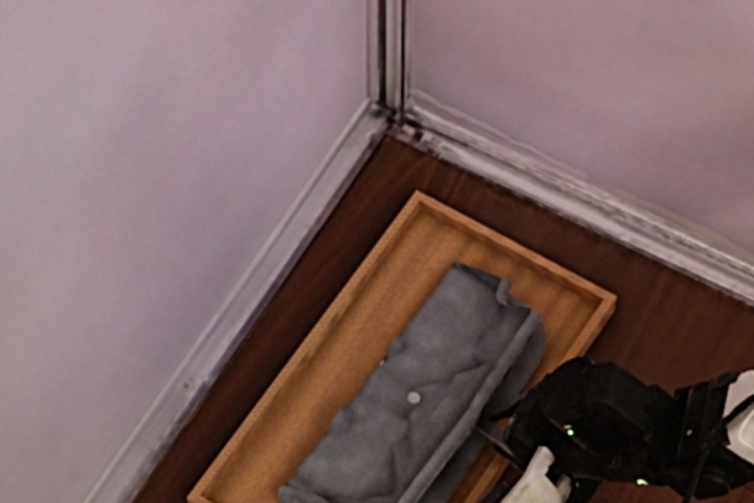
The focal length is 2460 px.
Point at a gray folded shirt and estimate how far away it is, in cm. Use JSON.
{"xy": [379, 463], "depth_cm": 211.5}
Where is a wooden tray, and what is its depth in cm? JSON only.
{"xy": [297, 361], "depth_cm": 217.1}
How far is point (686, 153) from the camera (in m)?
2.205
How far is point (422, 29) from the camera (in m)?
2.276
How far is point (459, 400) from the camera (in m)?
2.121
